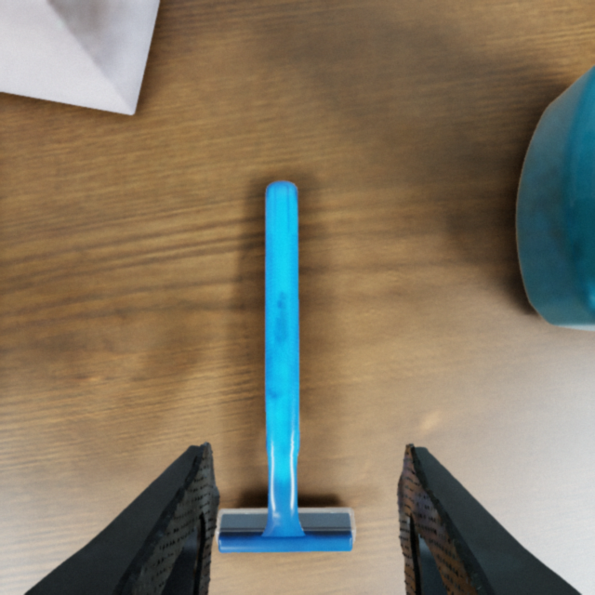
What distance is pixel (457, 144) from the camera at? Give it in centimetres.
Looks like 16.0 centimetres.
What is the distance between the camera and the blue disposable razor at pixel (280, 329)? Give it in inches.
Roughly 5.4 inches from the viewpoint.
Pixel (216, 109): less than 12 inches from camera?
yes
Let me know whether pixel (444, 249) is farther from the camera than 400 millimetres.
no
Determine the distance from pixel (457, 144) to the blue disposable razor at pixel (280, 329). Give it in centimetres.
8.8 centimetres
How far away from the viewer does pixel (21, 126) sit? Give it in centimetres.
About 15.9 centimetres.
